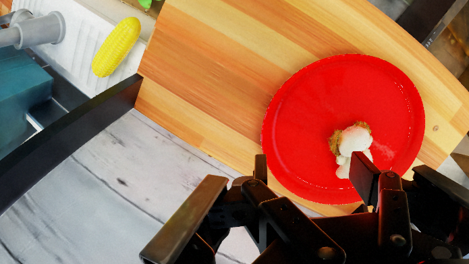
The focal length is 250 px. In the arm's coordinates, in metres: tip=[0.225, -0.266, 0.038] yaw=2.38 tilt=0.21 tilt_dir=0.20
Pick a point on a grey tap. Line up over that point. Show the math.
Grey tap: pixel (5, 39)
Where the gripper would land: (304, 107)
Gap right in the picture ≈ -0.333 m
Gap up in the picture ≈ 0.108 m
Picture right, in the arm's axes = (cos(yaw), sin(yaw)) = (cos(2.38), sin(2.38)) = (-0.724, 0.690)
Picture up, in the arm's axes = (-sin(yaw), cos(yaw)) = (-0.690, -0.724)
Move = gap right * picture right + gap up * picture up = -0.333 * (-0.724, 0.690) + 0.108 * (-0.690, -0.724) = (0.167, -0.308) m
Target = tip + move = (0.225, -0.266) + (0.167, -0.308) = (0.392, -0.574) m
Length of the move = sqrt(0.167^2 + (-0.308)^2) = 0.350 m
Lined up before moving (within 0.02 m)? 0.350 >= 0.02, so no
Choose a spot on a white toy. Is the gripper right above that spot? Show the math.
White toy: pixel (348, 138)
Where the gripper would land: (304, 107)
Gap right in the picture ≈ 0.044 m
Gap up in the picture ≈ -0.016 m
Picture right, in the arm's axes = (cos(yaw), sin(yaw)) = (cos(2.38), sin(2.38)) = (-0.724, 0.690)
Picture up, in the arm's axes = (-sin(yaw), cos(yaw)) = (-0.690, -0.724)
Move = gap right * picture right + gap up * picture up = 0.044 * (-0.724, 0.690) + (-0.016) * (-0.690, -0.724) = (-0.021, 0.042) m
Target = tip + move = (0.225, -0.266) + (-0.021, 0.042) = (0.204, -0.224) m
Length of the move = sqrt((-0.021)^2 + 0.042^2) = 0.047 m
Lined up (within 0.02 m)? 0.047 >= 0.02, so no
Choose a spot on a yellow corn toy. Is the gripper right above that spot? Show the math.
Yellow corn toy: pixel (114, 40)
Where the gripper would land: (304, 107)
Gap right in the picture ≈ -0.200 m
Gap up in the picture ≈ 0.080 m
Picture right, in the arm's axes = (cos(yaw), sin(yaw)) = (cos(2.38), sin(2.38)) = (-0.724, 0.690)
Picture up, in the arm's axes = (-sin(yaw), cos(yaw)) = (-0.690, -0.724)
Move = gap right * picture right + gap up * picture up = -0.200 * (-0.724, 0.690) + 0.080 * (-0.690, -0.724) = (0.090, -0.196) m
Target = tip + move = (0.225, -0.266) + (0.090, -0.196) = (0.315, -0.462) m
Length of the move = sqrt(0.090^2 + (-0.196)^2) = 0.216 m
Lined up (within 0.02 m)? 0.216 >= 0.02, so no
